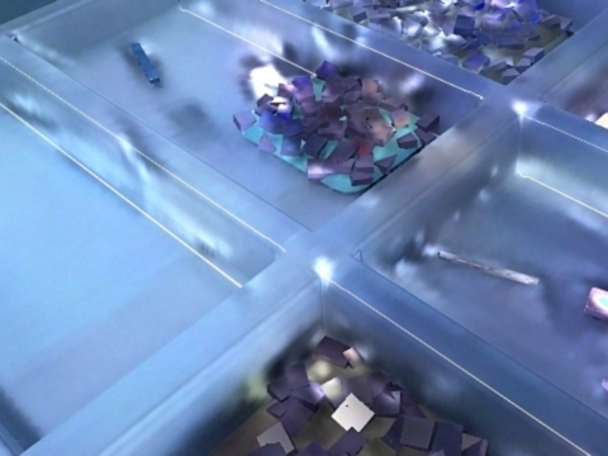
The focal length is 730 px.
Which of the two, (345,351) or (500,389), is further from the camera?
(345,351)

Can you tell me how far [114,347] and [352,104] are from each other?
11.7 centimetres

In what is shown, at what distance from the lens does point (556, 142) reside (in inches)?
8.82

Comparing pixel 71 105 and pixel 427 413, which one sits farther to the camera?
pixel 71 105

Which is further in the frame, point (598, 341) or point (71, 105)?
point (71, 105)

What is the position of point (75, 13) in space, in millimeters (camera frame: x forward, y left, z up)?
(299, 92, 87)

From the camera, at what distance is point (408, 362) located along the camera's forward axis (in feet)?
0.568

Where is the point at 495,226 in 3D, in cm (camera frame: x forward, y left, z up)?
(22.2, -5.9, 0.1)

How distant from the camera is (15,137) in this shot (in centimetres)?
26.8

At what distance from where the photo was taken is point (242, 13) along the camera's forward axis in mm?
304

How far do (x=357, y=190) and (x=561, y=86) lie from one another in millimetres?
78

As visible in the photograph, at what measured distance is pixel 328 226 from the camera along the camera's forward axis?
19.7 cm

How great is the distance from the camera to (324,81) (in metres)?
0.272

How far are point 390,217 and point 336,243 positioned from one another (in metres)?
0.018

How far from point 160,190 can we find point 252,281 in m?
0.057

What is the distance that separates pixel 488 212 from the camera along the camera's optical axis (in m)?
0.227

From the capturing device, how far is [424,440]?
6.44 inches
